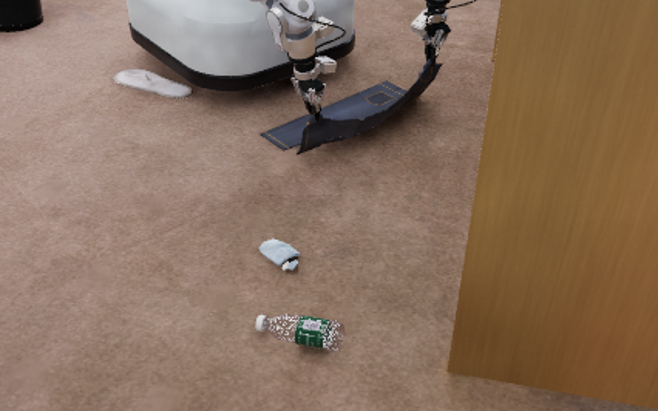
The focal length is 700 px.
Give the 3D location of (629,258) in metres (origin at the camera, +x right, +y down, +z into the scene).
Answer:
(0.454, 0.080, 1.027)

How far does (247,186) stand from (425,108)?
625 millimetres

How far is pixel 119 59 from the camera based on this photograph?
7.575ft

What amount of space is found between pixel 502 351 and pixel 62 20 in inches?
80.71

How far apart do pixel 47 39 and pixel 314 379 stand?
172.2 centimetres

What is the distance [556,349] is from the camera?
1173 mm

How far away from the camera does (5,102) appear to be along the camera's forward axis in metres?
2.078

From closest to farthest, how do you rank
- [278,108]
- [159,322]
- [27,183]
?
[159,322] < [27,183] < [278,108]

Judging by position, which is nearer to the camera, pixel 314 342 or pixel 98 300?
pixel 314 342

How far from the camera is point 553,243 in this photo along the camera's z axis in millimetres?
1044

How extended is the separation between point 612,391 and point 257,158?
104.7cm

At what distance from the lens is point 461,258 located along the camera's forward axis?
5.000 ft

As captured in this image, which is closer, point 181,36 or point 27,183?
point 27,183

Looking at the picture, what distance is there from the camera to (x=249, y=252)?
1.546 m

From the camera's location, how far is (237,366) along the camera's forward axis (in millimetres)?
1290

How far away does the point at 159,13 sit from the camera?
2023 mm

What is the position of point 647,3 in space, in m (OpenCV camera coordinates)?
(0.378, -0.239, 0.809)
